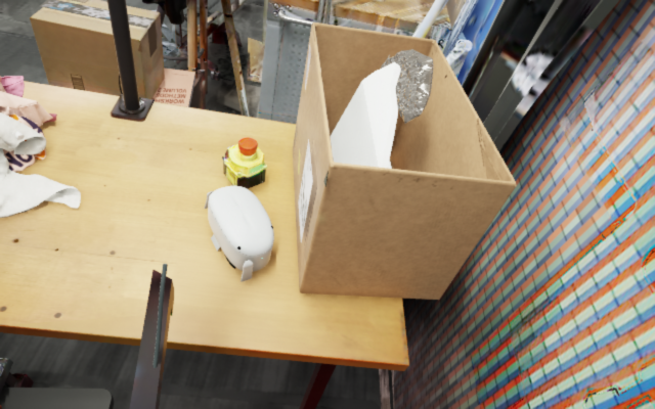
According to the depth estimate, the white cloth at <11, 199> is 80 cm from the camera.
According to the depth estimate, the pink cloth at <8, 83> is 88 cm from the camera.
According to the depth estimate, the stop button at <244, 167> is 88 cm from the camera.
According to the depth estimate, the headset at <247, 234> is 76 cm from the camera.
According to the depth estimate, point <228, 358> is 156 cm from the camera.
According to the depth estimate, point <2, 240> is 75 cm from the camera.
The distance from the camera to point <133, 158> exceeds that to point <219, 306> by 19 cm.
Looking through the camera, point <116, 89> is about 148 cm away.
